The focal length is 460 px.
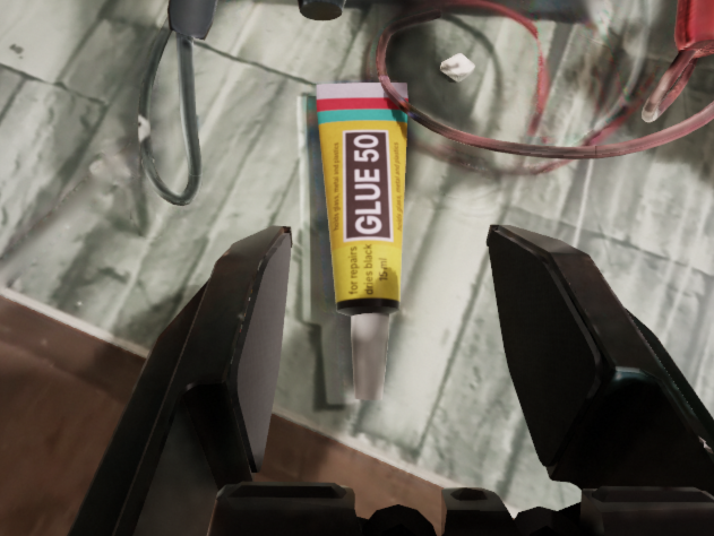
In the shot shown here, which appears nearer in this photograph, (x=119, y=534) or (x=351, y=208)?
(x=119, y=534)

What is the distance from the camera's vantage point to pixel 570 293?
0.070 meters

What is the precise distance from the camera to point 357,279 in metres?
0.135

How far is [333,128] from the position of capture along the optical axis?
6.12 inches

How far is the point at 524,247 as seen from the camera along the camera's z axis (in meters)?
0.087

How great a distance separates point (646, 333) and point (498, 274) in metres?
0.033

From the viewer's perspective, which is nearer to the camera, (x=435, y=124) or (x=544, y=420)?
(x=544, y=420)

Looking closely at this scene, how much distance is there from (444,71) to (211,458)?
152 mm

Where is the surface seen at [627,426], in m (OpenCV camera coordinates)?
(0.037, 0.022, 0.063)

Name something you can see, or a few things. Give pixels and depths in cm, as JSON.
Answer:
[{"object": "yellow glue tube", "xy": [361, 250], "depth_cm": 13.8}, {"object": "small white scrap", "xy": [457, 71], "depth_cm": 16.5}]

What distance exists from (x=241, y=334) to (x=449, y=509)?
0.043 meters

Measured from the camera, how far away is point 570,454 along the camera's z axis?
0.071 meters

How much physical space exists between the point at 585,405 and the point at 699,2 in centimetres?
8.4

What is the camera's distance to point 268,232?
9.9 centimetres

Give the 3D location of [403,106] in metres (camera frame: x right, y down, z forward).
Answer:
(0.016, -0.054, 0.153)

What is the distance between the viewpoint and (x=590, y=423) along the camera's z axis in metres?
0.065

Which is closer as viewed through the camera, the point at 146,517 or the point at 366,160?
the point at 146,517

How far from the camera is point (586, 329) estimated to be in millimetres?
65
